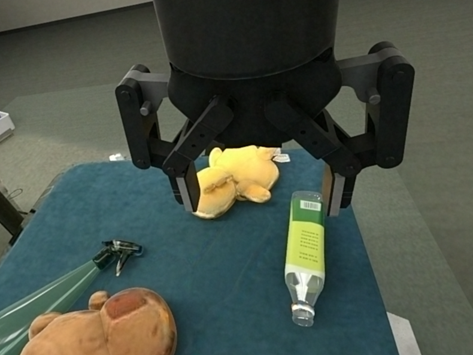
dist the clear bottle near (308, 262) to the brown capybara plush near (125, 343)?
10.4 in
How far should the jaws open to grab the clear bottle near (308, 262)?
2.1 in
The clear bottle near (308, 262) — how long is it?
8.2 in
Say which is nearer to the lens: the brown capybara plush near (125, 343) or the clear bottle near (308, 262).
The brown capybara plush
